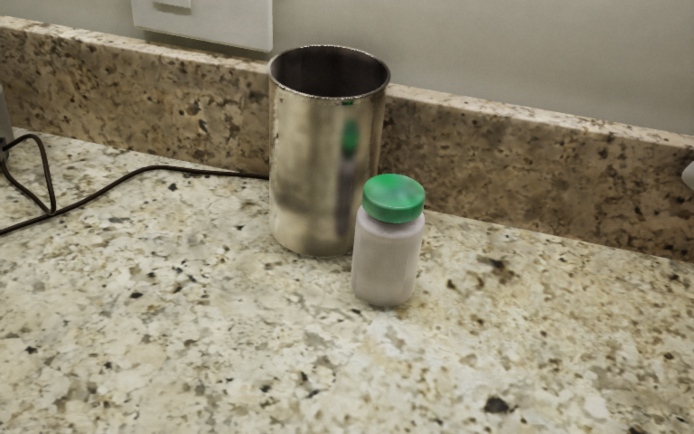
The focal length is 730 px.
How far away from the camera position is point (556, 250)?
1.952ft

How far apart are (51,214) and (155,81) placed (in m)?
0.142

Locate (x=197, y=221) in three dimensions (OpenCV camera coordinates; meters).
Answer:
(-0.122, 0.003, 0.594)

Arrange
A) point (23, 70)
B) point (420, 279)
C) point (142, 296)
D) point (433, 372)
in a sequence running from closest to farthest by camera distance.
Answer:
point (433, 372) → point (142, 296) → point (420, 279) → point (23, 70)

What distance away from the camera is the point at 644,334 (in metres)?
0.524

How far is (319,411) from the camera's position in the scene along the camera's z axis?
0.449m

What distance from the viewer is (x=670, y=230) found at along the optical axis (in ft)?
1.909

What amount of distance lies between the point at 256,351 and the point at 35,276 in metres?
0.177

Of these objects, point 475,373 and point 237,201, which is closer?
point 475,373

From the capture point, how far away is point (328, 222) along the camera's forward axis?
0.544 m

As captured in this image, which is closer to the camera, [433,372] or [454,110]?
[433,372]

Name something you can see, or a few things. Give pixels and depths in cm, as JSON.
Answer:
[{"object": "small jar", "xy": [378, 254], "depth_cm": 49.7}, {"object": "silver metal canister", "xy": [315, 156], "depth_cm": 50.9}]

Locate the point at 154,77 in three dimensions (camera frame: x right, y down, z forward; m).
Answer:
(-0.164, -0.119, 0.620)

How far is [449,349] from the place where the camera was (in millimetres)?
499

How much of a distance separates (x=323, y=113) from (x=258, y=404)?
7.61 inches

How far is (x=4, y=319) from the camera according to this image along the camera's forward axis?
1.617ft

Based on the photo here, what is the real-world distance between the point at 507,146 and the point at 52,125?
1.361ft

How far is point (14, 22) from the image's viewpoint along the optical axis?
2.087 ft
